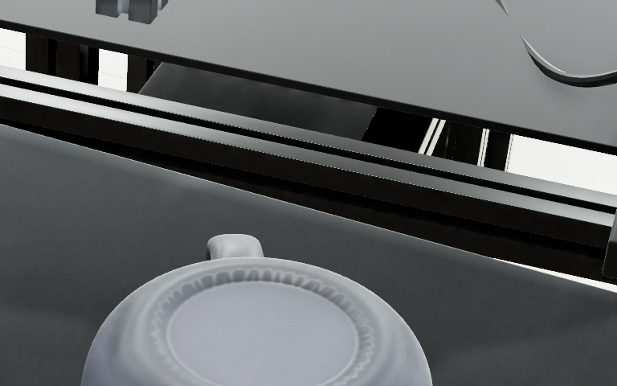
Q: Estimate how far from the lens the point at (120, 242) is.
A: 65.3 centimeters
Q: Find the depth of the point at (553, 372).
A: 61.0 centimeters
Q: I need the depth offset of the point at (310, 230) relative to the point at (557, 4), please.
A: -32.9 centimeters
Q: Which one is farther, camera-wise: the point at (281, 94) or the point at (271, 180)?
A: the point at (281, 94)
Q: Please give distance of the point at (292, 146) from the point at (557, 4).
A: 22.3 centimeters
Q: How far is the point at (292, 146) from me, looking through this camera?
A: 85.2 centimeters
